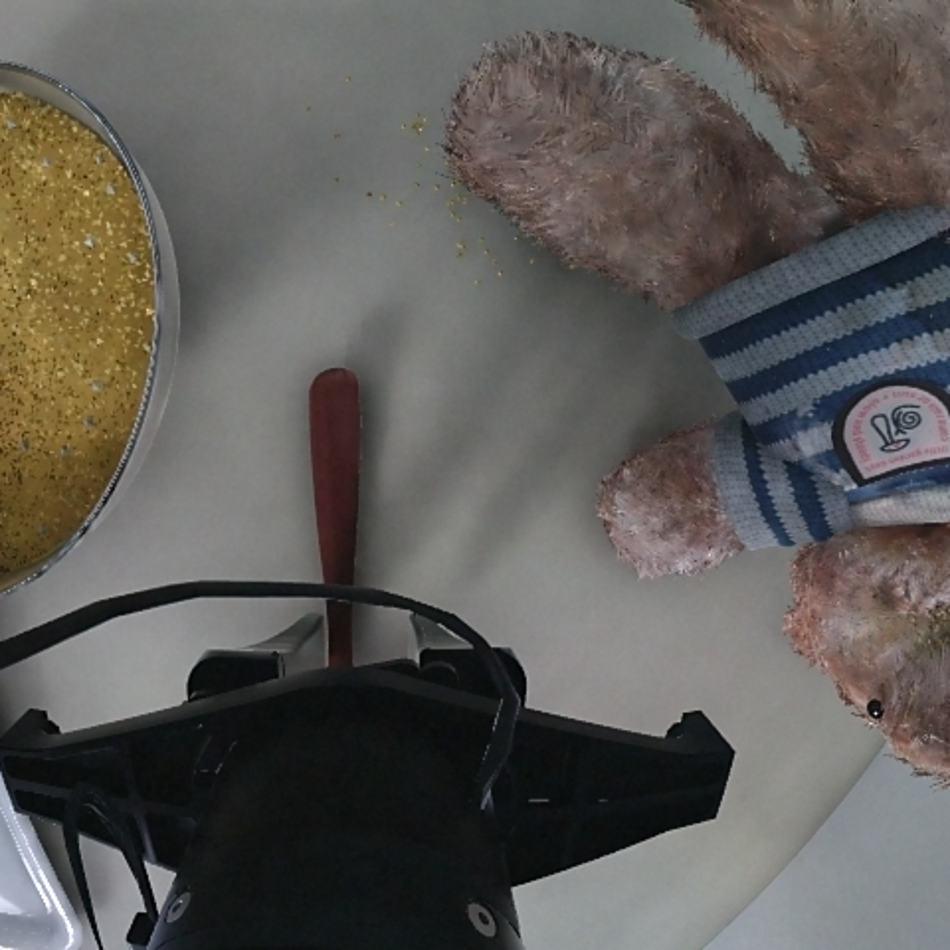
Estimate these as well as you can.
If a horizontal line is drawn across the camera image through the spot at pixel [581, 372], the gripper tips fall below it.
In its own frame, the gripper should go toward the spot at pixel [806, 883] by 25.7 cm to the right and 19.5 cm down.
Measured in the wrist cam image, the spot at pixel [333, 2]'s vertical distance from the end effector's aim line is 22.6 cm up.
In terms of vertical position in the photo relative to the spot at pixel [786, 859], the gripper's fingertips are further up.
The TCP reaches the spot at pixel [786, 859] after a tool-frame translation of 25.1 cm to the right, 19.0 cm down and 4.4 cm forward.
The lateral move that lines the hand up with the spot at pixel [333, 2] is 1.3 cm to the left.
